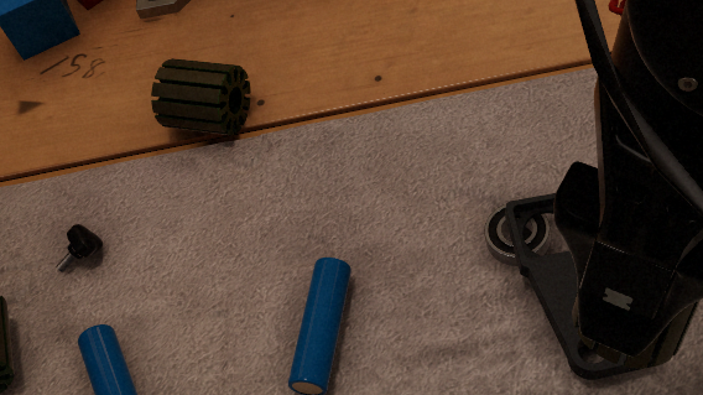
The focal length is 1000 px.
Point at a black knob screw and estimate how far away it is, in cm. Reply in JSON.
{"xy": [86, 239], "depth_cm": 52.5}
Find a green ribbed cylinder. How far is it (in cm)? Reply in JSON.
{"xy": [196, 87], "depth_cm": 55.3}
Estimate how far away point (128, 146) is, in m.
0.589
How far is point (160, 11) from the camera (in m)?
0.649
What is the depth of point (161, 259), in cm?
53.0
